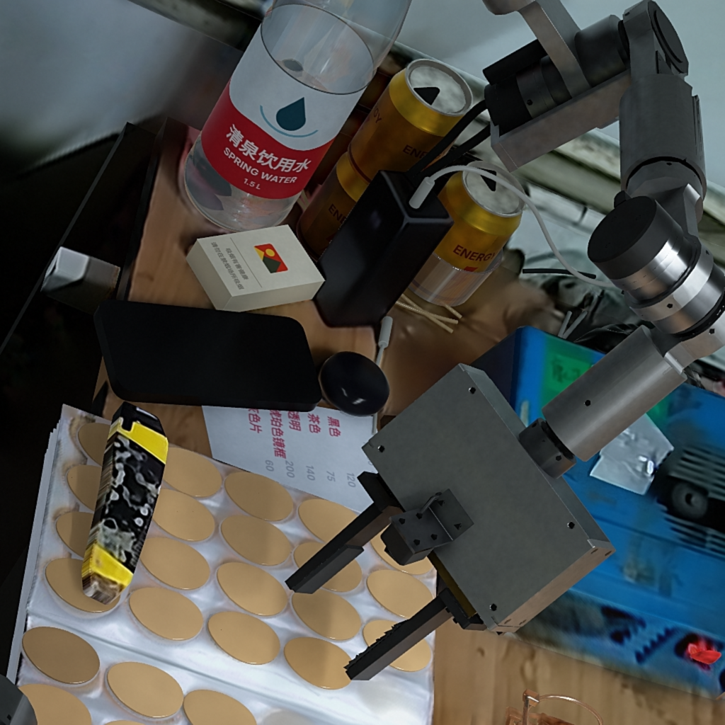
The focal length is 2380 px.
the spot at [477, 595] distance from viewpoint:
1.43 meters
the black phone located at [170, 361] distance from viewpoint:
1.69 meters
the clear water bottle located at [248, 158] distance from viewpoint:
1.76 meters
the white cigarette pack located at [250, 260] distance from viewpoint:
1.78 meters
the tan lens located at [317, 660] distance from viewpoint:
1.52 meters
